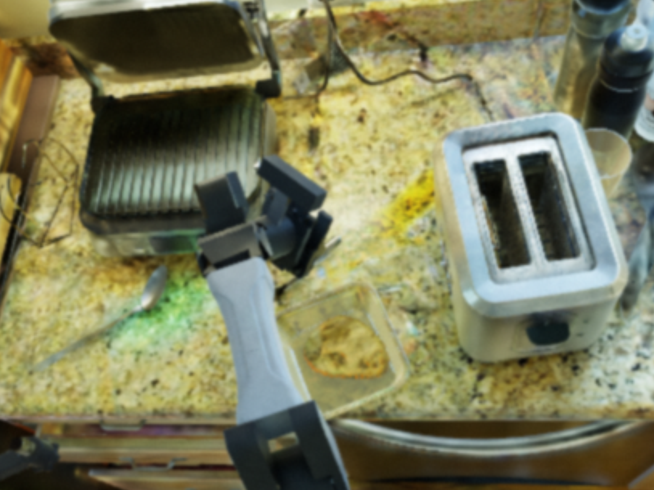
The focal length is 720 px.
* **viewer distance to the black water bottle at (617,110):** 39 inches
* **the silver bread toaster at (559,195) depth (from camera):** 35 inches
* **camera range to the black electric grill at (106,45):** 42 inches
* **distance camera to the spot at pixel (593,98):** 39 inches
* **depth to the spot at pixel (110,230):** 42 inches
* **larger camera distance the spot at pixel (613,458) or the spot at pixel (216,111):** The spot at pixel (613,458)
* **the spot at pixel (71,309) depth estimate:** 44 inches
